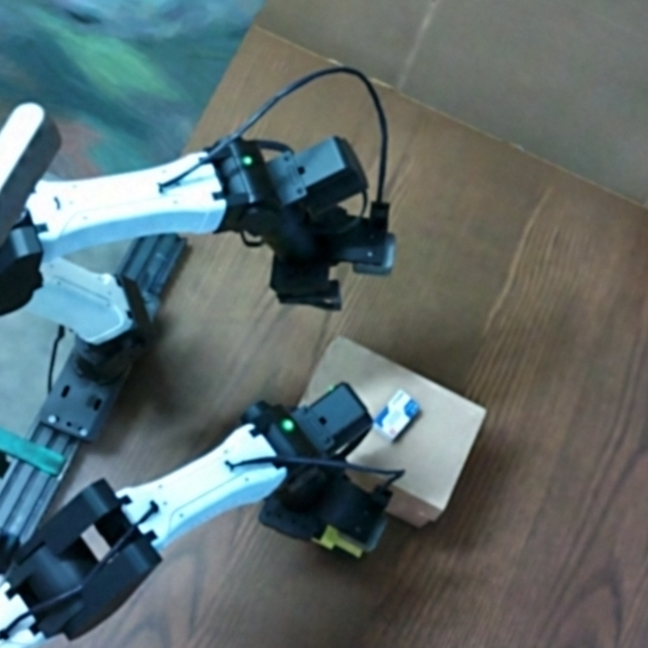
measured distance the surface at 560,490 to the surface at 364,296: 0.35 meters
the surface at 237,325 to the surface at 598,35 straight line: 0.56 meters
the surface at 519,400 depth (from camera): 1.74 meters
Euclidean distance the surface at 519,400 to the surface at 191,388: 0.42 meters
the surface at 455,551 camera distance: 1.64 meters
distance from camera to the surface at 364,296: 1.76 meters
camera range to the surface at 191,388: 1.66 meters
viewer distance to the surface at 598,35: 1.65 meters
